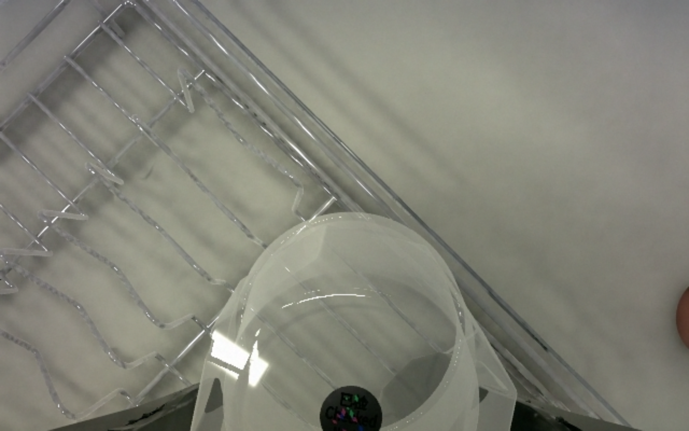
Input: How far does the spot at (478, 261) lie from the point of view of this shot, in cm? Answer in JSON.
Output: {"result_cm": 33}
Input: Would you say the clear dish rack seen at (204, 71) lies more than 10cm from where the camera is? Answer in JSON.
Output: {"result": true}
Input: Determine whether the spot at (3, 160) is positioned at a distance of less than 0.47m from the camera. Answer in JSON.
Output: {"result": true}
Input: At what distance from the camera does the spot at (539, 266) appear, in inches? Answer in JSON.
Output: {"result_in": 13}
